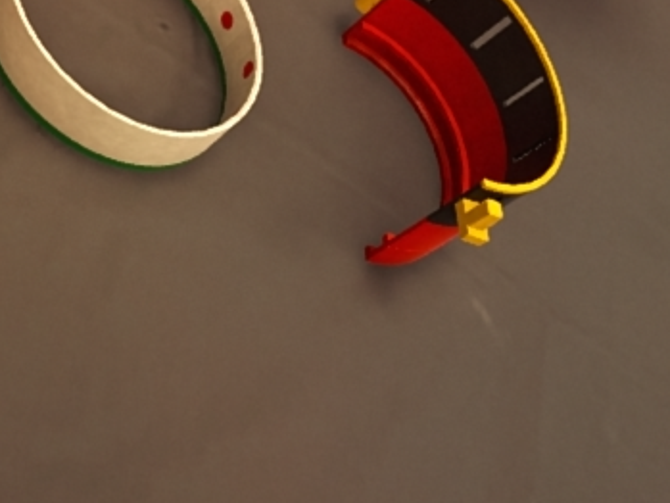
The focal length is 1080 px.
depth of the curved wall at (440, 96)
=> approx. 0.627 m
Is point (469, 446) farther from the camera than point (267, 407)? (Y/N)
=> Y
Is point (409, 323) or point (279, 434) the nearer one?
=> point (279, 434)
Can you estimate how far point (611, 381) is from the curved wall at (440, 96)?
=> approx. 0.197 m
